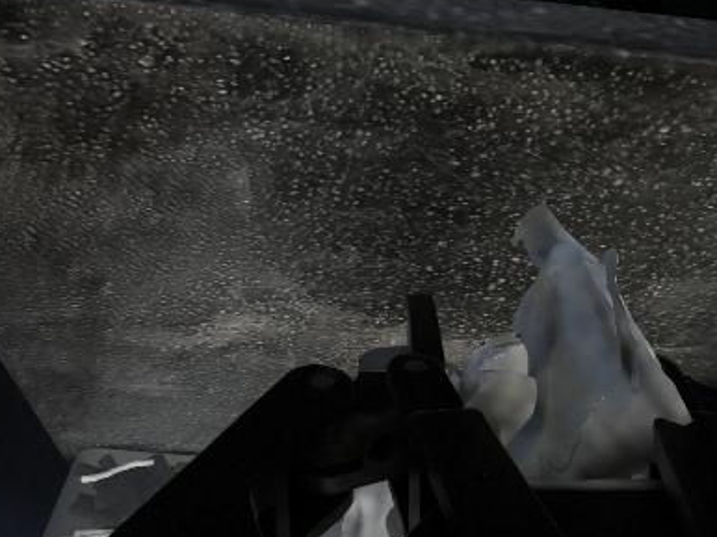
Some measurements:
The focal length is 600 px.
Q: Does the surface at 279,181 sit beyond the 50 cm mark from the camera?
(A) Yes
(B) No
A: B
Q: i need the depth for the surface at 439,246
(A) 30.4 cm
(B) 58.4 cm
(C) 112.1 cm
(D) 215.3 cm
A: A
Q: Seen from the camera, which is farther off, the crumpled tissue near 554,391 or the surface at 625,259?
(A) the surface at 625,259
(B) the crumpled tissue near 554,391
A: A
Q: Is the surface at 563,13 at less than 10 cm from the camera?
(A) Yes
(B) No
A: B
